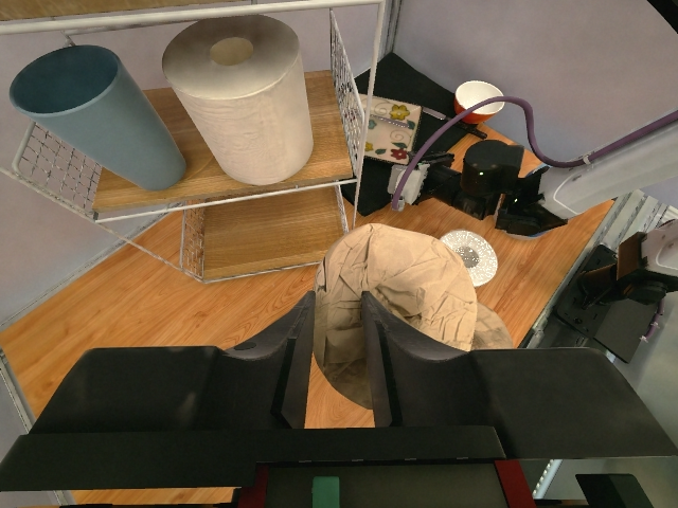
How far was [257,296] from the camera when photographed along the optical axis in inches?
18.99

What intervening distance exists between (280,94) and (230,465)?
228 mm

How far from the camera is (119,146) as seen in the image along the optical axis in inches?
8.03

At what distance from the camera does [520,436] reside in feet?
0.096

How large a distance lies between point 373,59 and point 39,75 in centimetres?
26.2

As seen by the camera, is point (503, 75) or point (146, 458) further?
point (503, 75)

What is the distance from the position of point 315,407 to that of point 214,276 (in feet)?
1.002

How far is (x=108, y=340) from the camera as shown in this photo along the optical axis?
1.485 feet

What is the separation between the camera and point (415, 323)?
0.474 feet

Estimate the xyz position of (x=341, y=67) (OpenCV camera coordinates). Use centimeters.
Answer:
(0.3, -21.1, 27.7)

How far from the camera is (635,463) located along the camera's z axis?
0.380 m

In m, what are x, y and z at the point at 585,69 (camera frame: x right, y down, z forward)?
(0.510, -0.383, 0.508)

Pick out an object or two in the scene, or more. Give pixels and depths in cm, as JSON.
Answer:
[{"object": "blue cup", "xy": [124, 144], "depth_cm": 20.5}, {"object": "white paper towel roll", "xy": [224, 84], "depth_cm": 18.5}, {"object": "wire shelf", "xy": [290, 220], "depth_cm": 53.0}]

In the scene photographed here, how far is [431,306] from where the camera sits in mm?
144

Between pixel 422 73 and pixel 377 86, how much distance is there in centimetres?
14.3

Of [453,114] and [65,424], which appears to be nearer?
[65,424]

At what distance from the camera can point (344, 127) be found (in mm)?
311

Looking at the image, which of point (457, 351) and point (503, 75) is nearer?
point (457, 351)
